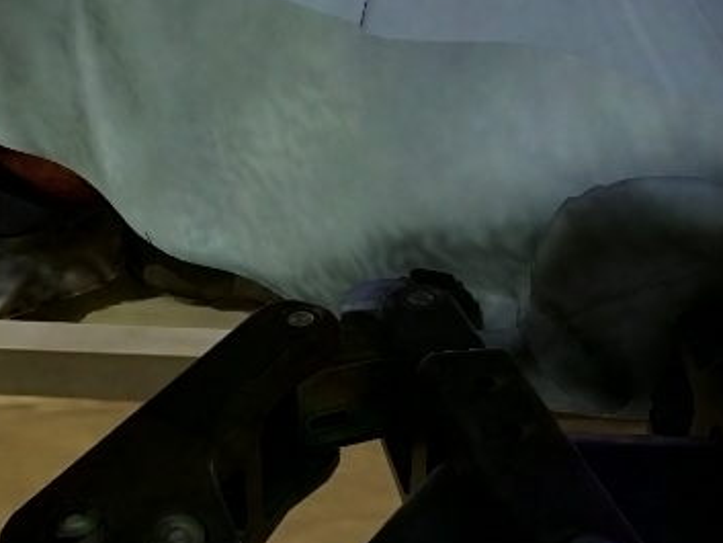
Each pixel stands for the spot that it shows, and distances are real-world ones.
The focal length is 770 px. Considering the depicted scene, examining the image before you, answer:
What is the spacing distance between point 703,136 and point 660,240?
20 mm

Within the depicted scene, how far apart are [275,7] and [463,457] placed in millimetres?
90

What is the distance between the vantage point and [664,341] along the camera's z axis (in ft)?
0.405

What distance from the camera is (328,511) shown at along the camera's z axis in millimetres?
267

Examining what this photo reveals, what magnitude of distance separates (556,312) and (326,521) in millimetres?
171

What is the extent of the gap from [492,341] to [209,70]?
0.249ft

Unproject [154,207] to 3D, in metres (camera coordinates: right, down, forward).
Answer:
(-0.048, -0.015, 0.175)

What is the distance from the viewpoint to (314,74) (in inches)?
5.26

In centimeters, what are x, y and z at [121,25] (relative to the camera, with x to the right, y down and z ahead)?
(-5.1, -5.2, 15.8)

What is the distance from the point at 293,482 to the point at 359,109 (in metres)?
0.061

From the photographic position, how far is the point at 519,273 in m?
0.128

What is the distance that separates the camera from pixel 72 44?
18.1 centimetres

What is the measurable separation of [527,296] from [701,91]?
40mm

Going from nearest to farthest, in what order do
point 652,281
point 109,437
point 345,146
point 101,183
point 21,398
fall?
point 109,437 → point 652,281 → point 345,146 → point 101,183 → point 21,398

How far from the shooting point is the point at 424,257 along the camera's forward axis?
0.442ft

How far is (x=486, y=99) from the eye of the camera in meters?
0.125

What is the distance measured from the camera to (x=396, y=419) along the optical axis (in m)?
0.123

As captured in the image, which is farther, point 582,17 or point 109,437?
point 582,17

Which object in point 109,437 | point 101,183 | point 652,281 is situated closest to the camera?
point 109,437

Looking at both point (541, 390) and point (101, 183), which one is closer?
point (541, 390)

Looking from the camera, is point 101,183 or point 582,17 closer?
point 582,17

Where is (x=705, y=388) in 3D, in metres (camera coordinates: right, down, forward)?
(0.043, 0.015, 0.102)

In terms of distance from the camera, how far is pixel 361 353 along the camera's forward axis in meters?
0.117
